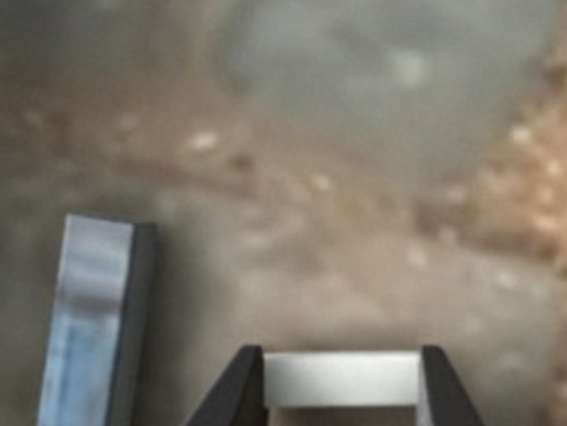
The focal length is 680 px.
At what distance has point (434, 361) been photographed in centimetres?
9.5

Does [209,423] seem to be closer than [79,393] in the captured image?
Yes

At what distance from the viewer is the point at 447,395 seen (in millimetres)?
86

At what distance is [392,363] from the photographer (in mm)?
104

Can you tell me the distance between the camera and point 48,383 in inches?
4.29

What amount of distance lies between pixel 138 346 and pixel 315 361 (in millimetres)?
31

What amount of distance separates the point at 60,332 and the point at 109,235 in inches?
0.66

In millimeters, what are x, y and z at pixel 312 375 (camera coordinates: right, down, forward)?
(4, 25, 106)

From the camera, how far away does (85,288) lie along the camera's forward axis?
10.8 cm

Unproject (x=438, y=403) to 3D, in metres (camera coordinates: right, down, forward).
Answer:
(0.020, 0.024, 0.084)

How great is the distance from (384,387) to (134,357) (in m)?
0.04

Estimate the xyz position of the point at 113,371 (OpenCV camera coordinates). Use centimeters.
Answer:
(-2.6, 2.4, 10.8)

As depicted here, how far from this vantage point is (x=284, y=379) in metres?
0.11

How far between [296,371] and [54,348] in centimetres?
3.7

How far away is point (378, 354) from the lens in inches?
4.20

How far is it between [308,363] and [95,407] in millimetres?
33

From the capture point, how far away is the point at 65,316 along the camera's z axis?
4.28 inches

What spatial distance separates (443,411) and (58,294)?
61 mm

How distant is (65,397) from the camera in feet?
0.36
